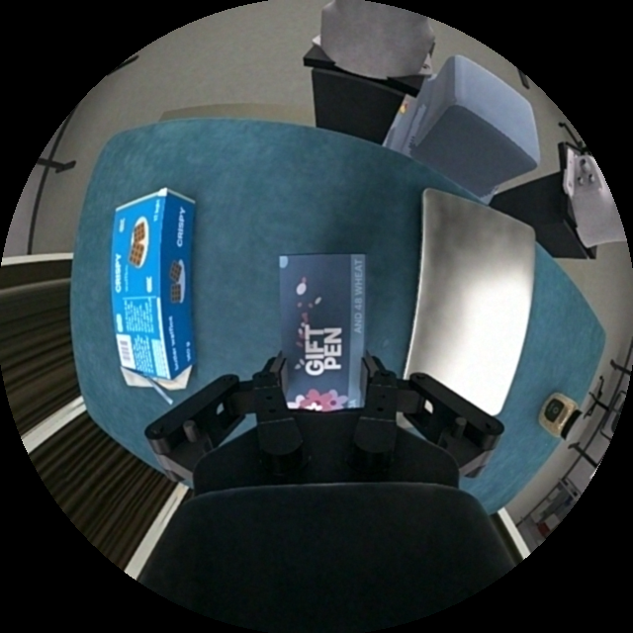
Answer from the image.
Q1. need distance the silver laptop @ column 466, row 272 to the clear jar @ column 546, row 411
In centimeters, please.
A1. 39.4 cm

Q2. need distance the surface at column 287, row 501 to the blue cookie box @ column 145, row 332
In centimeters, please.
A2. 25.7 cm

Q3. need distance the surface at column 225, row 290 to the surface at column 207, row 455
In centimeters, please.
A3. 21.6 cm

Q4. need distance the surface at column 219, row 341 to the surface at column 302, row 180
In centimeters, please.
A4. 21.6 cm

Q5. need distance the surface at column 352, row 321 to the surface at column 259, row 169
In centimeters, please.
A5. 21.2 cm

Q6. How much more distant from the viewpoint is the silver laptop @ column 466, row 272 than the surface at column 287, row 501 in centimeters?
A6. 19.1 cm

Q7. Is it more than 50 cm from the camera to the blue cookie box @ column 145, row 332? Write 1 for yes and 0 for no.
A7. 0

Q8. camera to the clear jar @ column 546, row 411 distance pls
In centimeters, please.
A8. 24.4 cm

